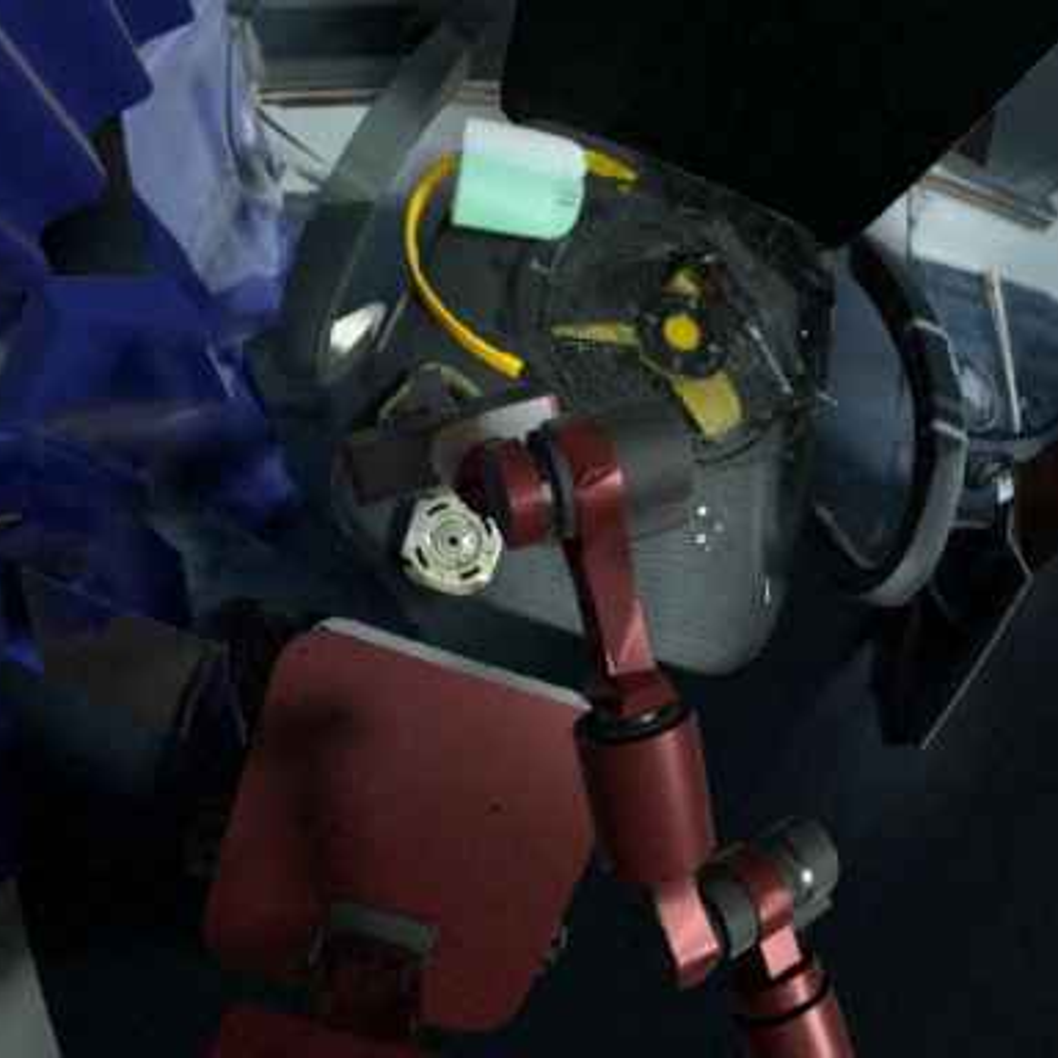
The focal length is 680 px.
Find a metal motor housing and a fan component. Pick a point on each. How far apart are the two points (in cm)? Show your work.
Metal motor housing: at (458, 541), depth: about 62.9 cm
Fan component: at (706, 354), depth: about 64.8 cm
Difference across the image: about 31.8 cm
Depth difference = 64.8 - 62.9 = 1.9 cm
Straight-line distance = sqrt(difference across the image^2 + depth difference^2) = sqrt(31.8^2 + 1.9^2) = 31.9 cm
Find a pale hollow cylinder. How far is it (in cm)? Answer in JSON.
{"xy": [519, 191], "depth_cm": 58.0}
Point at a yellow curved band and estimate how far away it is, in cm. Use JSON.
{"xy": [444, 315], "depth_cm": 65.1}
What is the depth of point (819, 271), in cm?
69.0
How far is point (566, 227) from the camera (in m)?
0.613
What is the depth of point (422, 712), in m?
0.950
